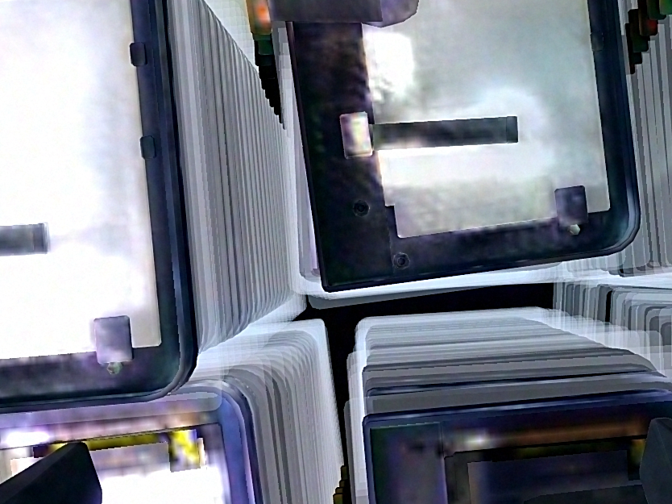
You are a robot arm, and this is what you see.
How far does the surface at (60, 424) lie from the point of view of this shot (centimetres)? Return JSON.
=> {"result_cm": 16.3}
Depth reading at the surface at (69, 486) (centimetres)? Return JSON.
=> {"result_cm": 10.1}
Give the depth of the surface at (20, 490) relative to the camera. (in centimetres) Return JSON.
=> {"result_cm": 8.8}
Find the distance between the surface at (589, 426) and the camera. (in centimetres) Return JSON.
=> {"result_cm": 15.6}
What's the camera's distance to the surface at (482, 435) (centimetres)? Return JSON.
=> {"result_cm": 15.7}
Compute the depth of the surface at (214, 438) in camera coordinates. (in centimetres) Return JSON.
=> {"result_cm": 15.9}
